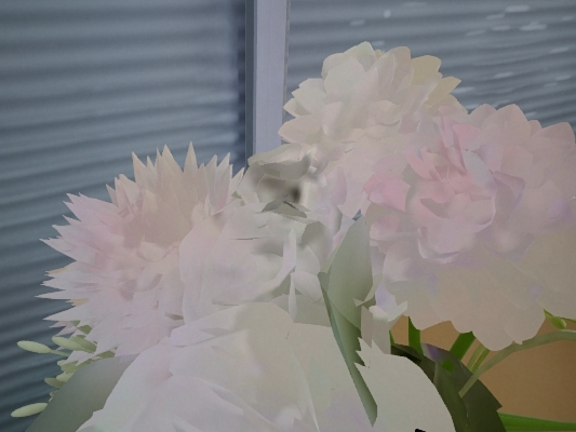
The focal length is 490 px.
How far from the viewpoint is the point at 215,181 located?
14.7cm

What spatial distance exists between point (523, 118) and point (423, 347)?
0.300ft

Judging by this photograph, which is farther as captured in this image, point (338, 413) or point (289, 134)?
point (289, 134)

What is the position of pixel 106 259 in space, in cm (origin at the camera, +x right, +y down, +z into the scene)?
(-4.9, 1.2, 13.4)

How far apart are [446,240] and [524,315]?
0.072 ft

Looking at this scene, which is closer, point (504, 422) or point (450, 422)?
point (450, 422)

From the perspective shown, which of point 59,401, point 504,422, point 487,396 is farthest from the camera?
point 504,422

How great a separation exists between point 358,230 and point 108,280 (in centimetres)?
6.8

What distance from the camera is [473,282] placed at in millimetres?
88

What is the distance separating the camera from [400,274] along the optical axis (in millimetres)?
92

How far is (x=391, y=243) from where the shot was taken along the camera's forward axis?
9.7cm

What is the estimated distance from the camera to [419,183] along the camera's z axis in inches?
3.65

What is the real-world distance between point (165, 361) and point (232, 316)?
15 mm

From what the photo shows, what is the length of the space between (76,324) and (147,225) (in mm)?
36

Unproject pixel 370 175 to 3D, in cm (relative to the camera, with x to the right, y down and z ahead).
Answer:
(1.9, -1.0, 11.7)

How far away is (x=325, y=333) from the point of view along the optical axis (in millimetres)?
91

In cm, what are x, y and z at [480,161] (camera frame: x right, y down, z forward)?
(3.4, -1.0, 8.7)

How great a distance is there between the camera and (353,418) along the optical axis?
0.281 ft

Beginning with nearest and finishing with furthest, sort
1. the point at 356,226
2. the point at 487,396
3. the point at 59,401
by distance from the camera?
the point at 356,226 < the point at 59,401 < the point at 487,396

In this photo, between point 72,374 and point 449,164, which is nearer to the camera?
point 449,164

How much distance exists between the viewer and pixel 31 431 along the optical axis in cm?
11.4

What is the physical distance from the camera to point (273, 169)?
10.3 centimetres

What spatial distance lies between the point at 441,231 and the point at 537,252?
0.016 metres
